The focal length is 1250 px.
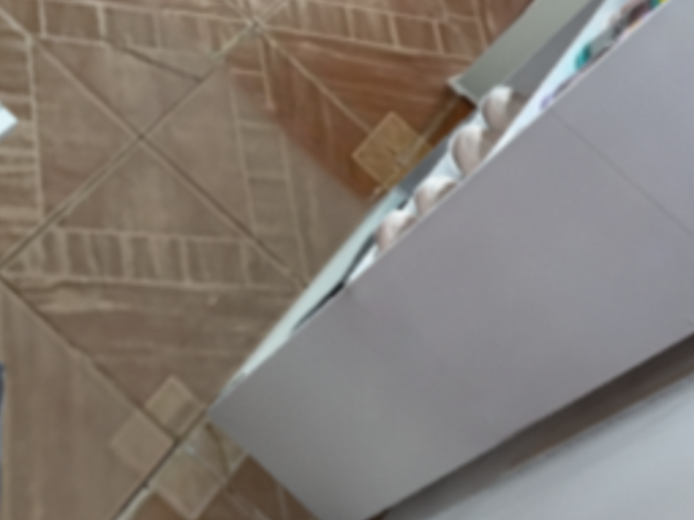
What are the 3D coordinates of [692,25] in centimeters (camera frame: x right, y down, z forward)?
(30.4, -21.0, 116.5)

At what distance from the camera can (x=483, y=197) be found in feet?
4.603

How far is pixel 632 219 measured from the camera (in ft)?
4.345

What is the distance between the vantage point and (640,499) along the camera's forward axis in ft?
4.212

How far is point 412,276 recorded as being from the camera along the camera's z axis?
1531 mm

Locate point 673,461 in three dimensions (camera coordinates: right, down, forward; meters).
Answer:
(0.315, 0.197, 1.292)

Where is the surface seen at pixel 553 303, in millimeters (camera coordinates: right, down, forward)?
(226, 48, 1446)

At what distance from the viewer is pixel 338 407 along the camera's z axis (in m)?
1.757

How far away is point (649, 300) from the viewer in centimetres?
137.8

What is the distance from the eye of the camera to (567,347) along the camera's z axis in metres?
1.476

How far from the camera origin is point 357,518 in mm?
1895

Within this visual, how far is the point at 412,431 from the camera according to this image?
170.8 centimetres
